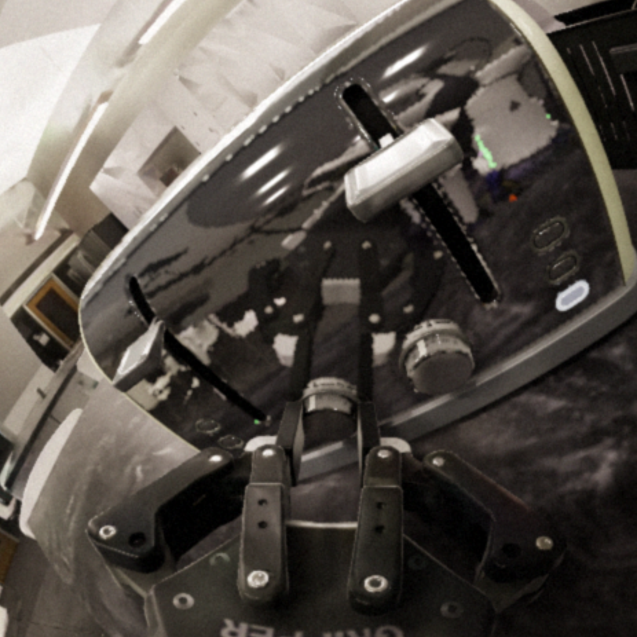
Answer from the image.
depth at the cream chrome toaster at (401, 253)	12 centimeters
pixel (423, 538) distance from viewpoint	15 centimeters
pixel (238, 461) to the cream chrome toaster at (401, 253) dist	9 centimeters
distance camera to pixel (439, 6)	8 centimeters
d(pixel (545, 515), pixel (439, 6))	20 centimeters
